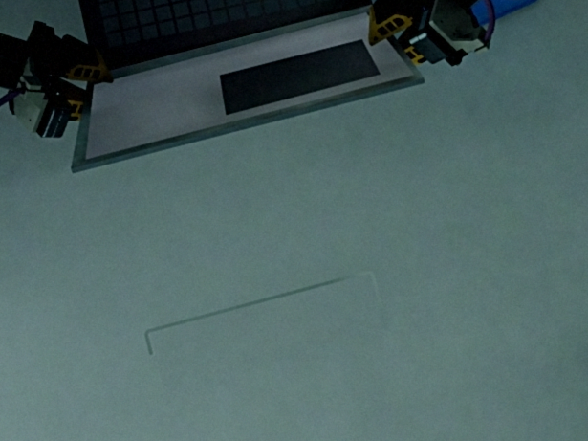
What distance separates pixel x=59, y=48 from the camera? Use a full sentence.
Along the camera's viewing axis, pixel x=59, y=48 is 1.3 metres out.

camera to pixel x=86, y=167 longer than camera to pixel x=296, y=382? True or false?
False.

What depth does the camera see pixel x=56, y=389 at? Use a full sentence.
Looking through the camera, pixel x=56, y=389 is about 1.5 metres away.

